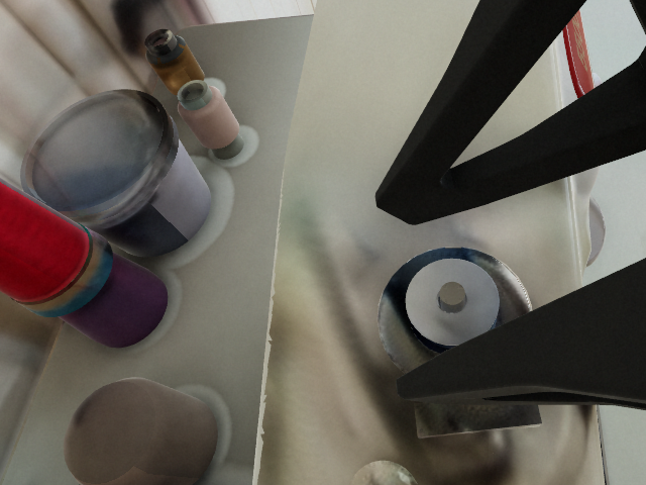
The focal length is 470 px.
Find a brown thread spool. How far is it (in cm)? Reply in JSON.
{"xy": [170, 67], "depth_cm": 44.3}
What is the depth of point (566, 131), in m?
0.099
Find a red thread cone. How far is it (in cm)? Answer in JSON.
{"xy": [60, 269], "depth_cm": 29.1}
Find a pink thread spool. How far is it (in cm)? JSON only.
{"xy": [201, 104], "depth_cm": 39.4}
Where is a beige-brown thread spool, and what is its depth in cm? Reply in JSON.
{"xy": [151, 419], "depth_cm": 26.9}
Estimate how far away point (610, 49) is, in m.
0.443
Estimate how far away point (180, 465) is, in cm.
28.8
